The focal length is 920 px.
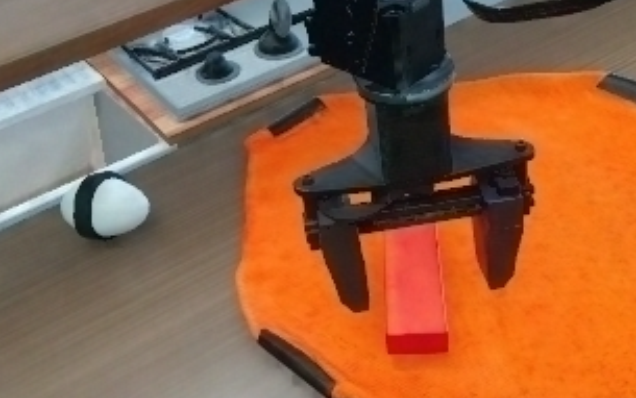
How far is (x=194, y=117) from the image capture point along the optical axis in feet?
3.078

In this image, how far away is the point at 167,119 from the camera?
3.082ft

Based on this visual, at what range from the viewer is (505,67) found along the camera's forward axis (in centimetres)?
65.5

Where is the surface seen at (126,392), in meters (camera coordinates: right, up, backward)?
(-0.093, -0.093, -0.452)

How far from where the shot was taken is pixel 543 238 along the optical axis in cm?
50.7

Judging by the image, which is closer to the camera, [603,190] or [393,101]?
[393,101]

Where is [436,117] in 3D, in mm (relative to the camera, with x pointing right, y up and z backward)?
(47, 32, -360)

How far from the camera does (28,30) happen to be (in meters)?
0.491

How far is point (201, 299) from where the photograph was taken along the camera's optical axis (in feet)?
1.635

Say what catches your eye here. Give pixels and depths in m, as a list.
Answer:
- red block (411,257): 0.484 m
- white egg (99,196): 0.520 m

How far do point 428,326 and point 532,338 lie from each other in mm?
52

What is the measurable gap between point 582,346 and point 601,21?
334 millimetres

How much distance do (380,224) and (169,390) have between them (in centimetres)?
13.9

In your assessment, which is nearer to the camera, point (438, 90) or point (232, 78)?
point (438, 90)

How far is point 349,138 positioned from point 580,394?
0.781 feet

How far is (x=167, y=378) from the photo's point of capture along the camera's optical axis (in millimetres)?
457

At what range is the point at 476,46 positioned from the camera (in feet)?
2.237

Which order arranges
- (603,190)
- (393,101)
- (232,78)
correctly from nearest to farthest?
(393,101) < (603,190) < (232,78)
